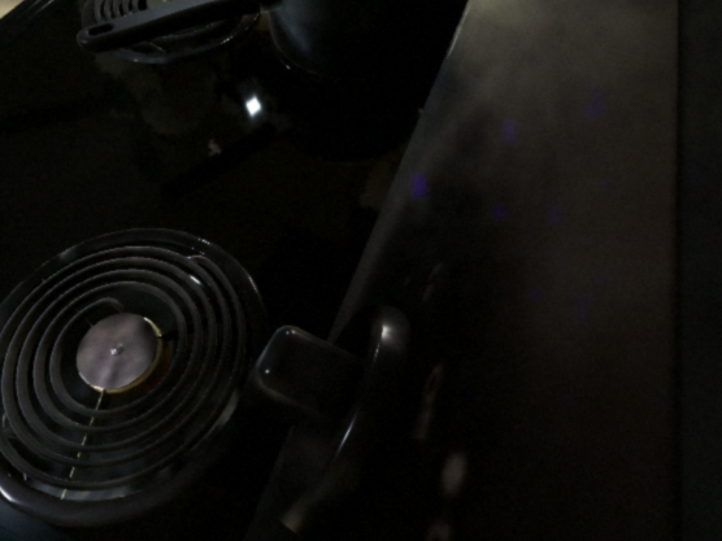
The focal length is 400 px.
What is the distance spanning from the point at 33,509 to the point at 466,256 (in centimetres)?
32.9

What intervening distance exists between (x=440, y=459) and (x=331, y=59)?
1.482 ft

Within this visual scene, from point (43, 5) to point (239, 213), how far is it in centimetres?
44.1

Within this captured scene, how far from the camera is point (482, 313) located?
54 millimetres

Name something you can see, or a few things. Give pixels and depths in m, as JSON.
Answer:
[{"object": "black pot", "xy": [329, 31], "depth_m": 0.399}, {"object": "stove knob", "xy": [366, 398], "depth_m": 0.061}]

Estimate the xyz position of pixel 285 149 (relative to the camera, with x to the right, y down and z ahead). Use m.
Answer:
(-0.081, -0.123, 0.408)

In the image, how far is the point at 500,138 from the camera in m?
0.081

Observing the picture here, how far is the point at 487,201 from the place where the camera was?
2.80 inches

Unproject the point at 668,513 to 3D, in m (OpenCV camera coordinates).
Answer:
(0.017, 0.013, 0.024)

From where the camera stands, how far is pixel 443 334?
0.061 m

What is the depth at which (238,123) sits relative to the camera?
42.1cm

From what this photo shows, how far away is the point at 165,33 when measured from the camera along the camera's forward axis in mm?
347

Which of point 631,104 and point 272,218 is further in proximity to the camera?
point 272,218

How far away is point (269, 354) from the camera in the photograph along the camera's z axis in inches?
2.39

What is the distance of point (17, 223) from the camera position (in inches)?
13.36

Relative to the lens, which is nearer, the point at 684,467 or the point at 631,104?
the point at 684,467

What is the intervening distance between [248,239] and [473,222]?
30.6 centimetres

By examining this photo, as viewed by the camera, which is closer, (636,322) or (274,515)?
(636,322)
